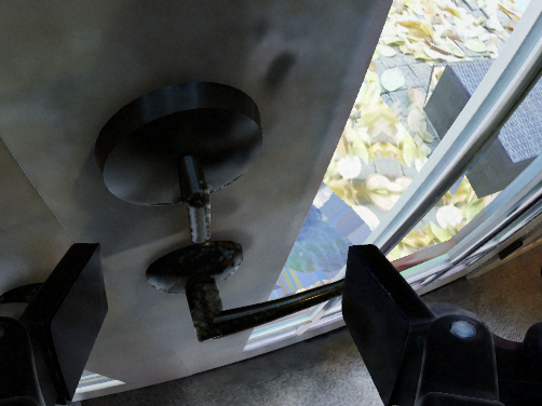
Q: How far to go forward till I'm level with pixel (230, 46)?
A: 3.4 centimetres
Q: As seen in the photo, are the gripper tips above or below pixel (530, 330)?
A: above
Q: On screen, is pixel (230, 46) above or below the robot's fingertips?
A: above
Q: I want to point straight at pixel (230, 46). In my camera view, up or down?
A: up
